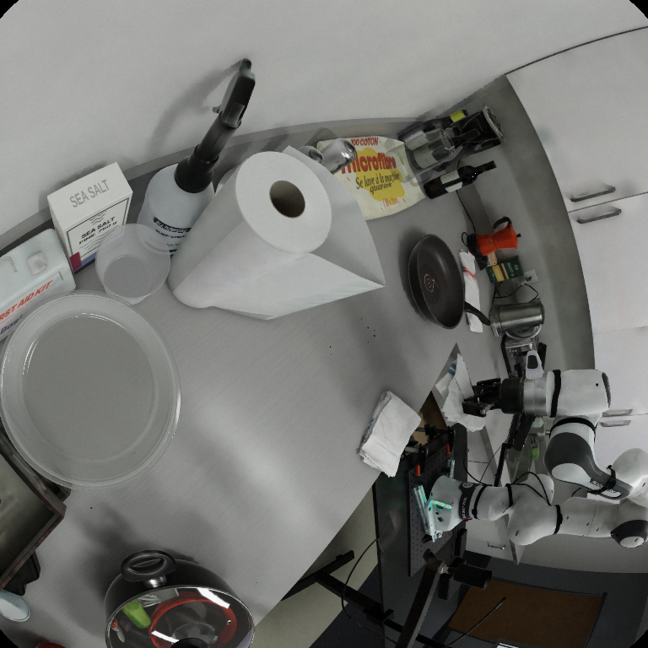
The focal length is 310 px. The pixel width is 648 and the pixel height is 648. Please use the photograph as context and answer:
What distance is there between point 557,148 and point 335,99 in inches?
31.98

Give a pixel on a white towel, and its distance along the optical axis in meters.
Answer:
(453,391), 0.597 meters

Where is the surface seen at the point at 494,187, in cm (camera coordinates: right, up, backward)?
(80.1, 64.2, -119.6)

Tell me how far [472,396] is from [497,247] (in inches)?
35.85

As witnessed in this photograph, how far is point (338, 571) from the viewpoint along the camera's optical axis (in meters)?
1.66

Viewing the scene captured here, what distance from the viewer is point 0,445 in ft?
0.64

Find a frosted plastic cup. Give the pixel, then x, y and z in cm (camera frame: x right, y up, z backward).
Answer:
[133, 261], at (-30.3, 10.0, -41.7)

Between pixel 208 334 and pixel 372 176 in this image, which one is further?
pixel 372 176

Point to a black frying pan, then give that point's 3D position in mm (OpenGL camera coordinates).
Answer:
[433, 283], at (368, 135, -984)

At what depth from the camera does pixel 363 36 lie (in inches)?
11.52

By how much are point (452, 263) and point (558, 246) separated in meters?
0.68

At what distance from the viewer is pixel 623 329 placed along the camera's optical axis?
836 mm

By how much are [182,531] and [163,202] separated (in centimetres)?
50.8

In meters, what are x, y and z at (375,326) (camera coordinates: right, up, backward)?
(0.131, -0.005, -0.765)

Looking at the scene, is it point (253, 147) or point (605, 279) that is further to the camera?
point (605, 279)

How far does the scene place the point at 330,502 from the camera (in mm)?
599

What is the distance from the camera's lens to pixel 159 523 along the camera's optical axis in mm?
374

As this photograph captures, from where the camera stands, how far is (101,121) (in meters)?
0.20

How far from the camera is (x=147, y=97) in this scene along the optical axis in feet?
0.72

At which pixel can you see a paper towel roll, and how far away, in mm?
(283,261), 297 mm

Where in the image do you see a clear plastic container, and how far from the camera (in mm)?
[62, 353], 312 mm

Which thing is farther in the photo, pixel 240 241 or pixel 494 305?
pixel 494 305
